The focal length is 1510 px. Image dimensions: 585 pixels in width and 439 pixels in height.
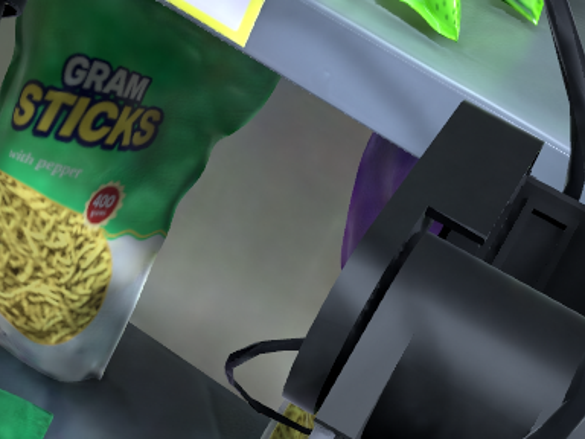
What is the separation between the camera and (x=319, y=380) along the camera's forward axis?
16.19 inches

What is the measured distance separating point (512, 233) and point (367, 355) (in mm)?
100

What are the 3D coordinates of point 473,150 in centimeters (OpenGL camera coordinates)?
(5.5, 2.1, -46.0)

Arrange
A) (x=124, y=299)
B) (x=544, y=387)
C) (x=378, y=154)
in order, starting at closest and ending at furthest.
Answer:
(x=544, y=387) < (x=378, y=154) < (x=124, y=299)

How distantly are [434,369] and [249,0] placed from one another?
0.772 feet

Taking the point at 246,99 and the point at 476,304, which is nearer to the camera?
the point at 476,304

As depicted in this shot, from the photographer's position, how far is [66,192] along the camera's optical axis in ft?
3.097

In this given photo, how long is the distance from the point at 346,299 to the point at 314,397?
0.102ft

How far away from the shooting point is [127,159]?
0.931 meters

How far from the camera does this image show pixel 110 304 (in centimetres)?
97.8

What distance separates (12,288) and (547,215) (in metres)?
0.555

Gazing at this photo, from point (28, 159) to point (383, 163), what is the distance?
225 millimetres

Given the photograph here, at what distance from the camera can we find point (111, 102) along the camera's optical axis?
92.7cm

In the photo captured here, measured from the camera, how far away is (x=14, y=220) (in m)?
0.960

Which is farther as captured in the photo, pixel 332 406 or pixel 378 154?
pixel 378 154

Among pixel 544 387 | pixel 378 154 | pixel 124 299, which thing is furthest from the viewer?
pixel 124 299

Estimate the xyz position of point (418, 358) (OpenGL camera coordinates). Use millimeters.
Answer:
(33, -37, -402)

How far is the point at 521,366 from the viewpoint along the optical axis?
1.313ft

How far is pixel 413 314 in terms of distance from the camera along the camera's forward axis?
404 millimetres

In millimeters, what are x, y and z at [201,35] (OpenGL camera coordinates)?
(-55, 111, -910)

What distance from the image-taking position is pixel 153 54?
3.014 ft

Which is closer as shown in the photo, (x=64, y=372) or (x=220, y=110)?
(x=220, y=110)

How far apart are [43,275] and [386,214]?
0.573 metres
